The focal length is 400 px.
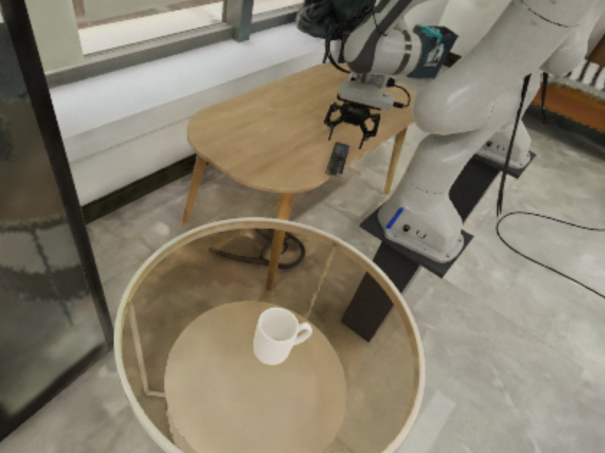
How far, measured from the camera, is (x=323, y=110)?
4.889 ft

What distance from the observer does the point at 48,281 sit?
2.499 ft

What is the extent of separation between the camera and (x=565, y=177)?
2423 millimetres

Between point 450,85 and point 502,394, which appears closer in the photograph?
point 450,85

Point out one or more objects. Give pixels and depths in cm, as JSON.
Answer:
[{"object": "white mug", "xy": [270, 341], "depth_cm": 66.1}, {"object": "round side table", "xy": [313, 393], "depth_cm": 70.5}]

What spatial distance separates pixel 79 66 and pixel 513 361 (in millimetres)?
1818

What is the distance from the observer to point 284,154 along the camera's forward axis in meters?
1.24

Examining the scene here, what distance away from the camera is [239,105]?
4.587 ft

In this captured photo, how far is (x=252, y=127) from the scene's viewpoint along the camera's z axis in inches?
51.72

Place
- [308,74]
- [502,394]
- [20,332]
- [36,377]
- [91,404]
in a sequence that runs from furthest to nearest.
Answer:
[308,74] → [502,394] → [91,404] → [36,377] → [20,332]

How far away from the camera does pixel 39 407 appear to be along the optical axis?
92.4cm

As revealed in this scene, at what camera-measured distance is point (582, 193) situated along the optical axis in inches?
91.90

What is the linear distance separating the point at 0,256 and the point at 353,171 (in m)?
1.63

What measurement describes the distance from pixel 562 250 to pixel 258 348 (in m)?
1.72

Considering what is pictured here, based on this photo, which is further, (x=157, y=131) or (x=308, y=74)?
(x=308, y=74)

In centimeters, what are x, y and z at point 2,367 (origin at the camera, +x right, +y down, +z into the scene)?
(-63.7, 29.8, 75.5)

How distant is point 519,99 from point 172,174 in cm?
126.5

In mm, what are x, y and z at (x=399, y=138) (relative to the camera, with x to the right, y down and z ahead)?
(381, -355, 1758)
